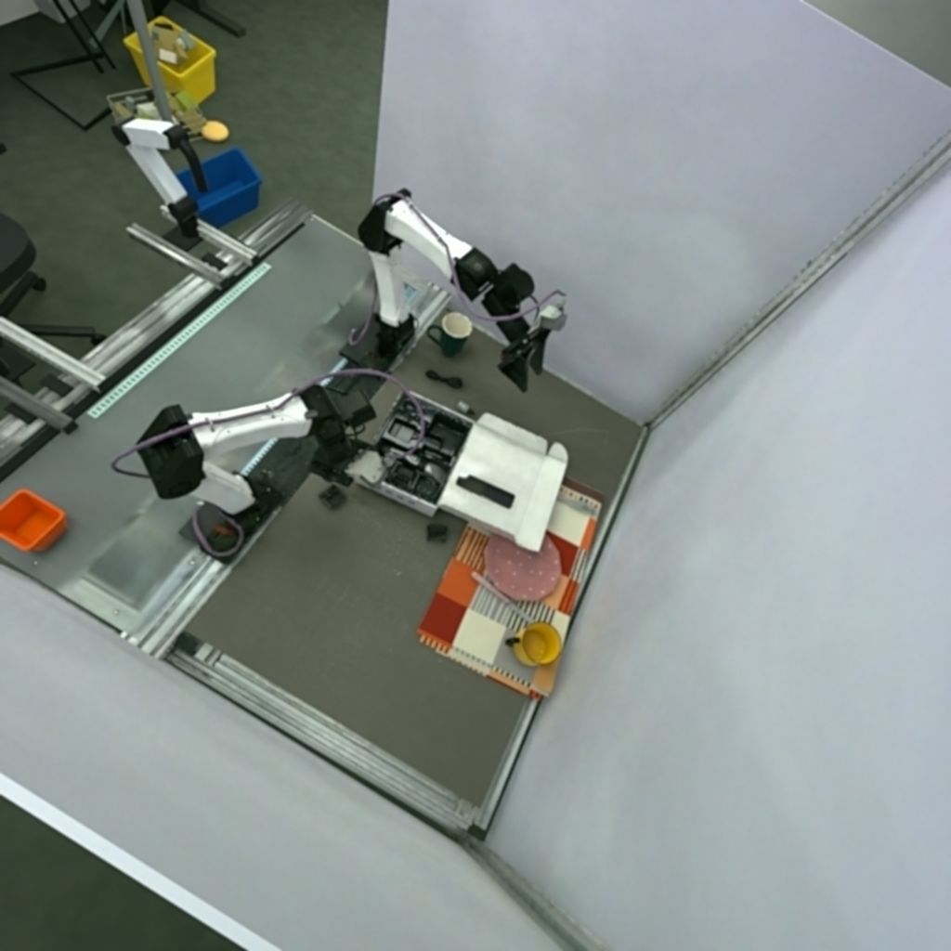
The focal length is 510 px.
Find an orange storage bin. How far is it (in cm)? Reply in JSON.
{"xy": [23, 520], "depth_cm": 104.3}
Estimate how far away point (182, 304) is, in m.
1.35
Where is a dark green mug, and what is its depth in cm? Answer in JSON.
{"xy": [452, 343], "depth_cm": 141.7}
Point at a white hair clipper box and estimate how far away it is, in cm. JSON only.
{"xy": [484, 480], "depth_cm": 128.1}
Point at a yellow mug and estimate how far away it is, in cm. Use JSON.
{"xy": [540, 641], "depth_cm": 120.0}
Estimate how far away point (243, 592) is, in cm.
109.8
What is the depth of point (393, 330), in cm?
129.7
